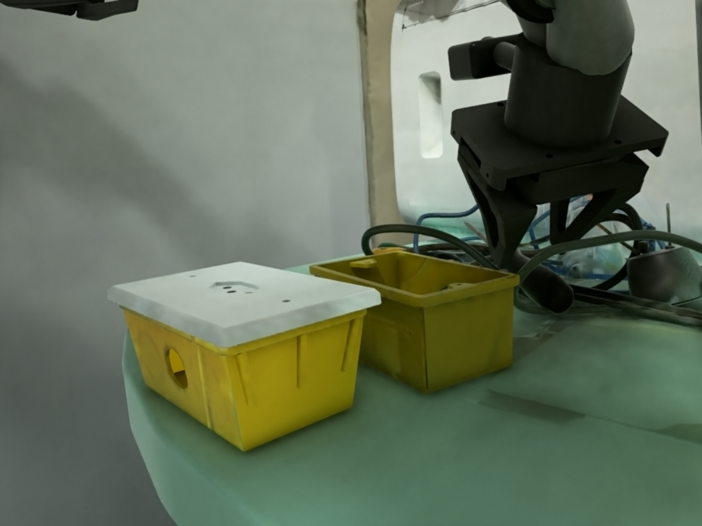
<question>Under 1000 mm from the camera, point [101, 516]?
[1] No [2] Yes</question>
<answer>2</answer>
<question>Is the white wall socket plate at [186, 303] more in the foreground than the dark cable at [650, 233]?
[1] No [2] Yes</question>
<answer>2</answer>
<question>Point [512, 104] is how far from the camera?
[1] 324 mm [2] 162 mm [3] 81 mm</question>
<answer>1</answer>
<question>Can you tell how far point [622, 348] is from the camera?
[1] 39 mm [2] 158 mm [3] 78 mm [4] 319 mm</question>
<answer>4</answer>
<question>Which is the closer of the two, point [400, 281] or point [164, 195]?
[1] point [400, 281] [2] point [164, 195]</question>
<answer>1</answer>
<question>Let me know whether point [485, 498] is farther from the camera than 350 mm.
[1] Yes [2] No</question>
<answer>2</answer>
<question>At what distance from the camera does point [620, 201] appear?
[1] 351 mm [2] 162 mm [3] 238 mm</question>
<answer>1</answer>
